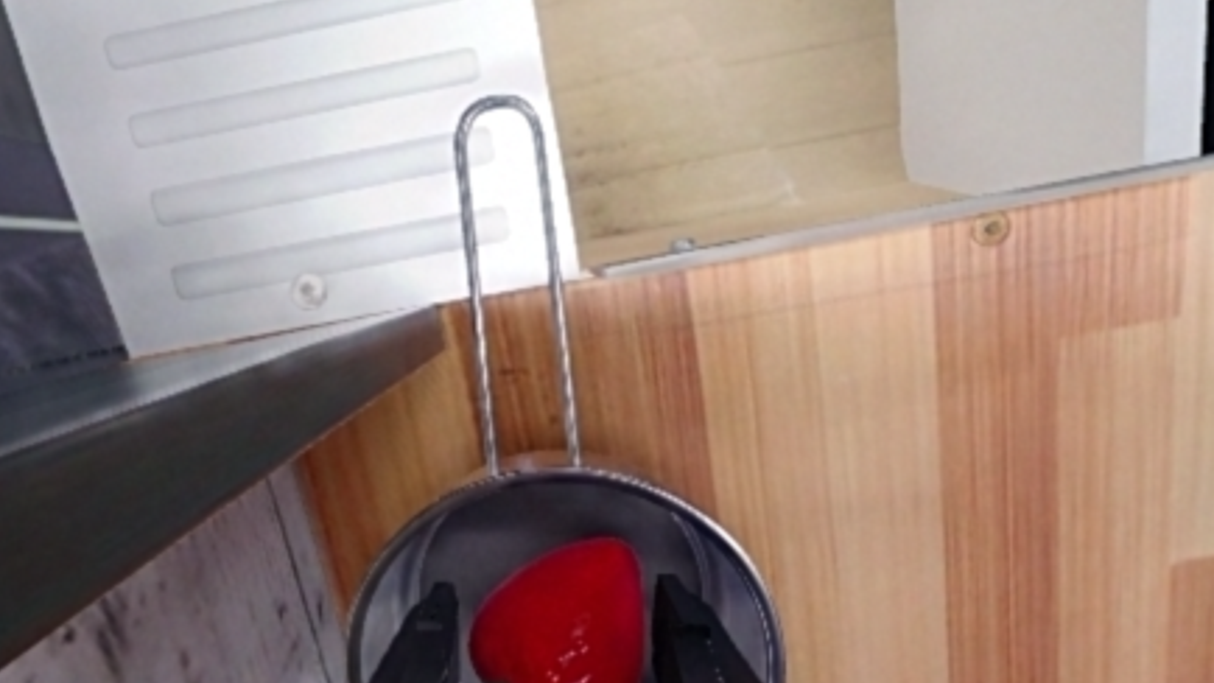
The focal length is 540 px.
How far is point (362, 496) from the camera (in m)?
0.146
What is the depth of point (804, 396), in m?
0.140
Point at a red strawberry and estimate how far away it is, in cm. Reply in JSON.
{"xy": [521, 636], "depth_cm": 11.6}
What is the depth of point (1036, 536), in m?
0.146
